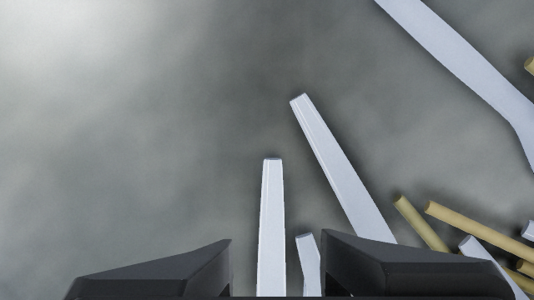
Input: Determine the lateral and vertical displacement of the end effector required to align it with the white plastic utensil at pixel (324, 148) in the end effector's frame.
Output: 0.016 m to the right, then 0.017 m up
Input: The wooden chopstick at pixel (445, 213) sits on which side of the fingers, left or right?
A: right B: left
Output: A
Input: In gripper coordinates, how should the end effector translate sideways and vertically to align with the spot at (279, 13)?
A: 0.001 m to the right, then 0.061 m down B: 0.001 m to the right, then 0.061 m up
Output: B
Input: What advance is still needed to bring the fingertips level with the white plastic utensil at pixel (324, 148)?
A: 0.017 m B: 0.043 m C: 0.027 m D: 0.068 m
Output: B
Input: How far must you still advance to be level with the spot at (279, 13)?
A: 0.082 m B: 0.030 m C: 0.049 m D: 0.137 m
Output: C
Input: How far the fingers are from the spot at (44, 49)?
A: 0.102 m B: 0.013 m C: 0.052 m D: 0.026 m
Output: A
